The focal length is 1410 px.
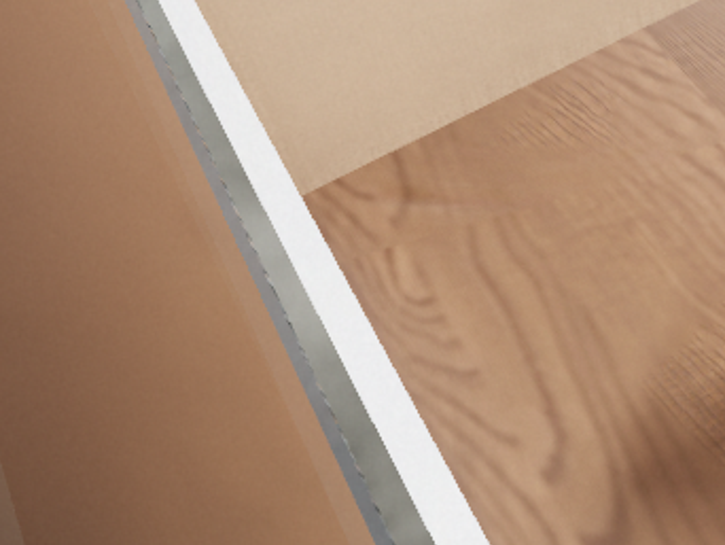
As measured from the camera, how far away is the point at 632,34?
1.250 metres

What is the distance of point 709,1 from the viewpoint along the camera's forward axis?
4.099 feet

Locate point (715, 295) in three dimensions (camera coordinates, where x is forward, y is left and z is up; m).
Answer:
(1.033, -0.264, -0.017)

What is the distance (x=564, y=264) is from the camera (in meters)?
1.100

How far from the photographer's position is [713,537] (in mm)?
905

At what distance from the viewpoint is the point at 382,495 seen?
1922mm

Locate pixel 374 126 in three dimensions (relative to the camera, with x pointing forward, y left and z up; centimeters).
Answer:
(122.0, -1.1, 12.5)

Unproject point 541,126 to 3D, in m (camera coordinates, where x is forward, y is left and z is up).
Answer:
(1.210, -0.154, 0.126)

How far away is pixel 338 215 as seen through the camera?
1.214 m

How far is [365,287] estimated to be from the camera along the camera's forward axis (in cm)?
115.0

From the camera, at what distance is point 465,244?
45.13 inches

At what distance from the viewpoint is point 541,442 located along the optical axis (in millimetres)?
997
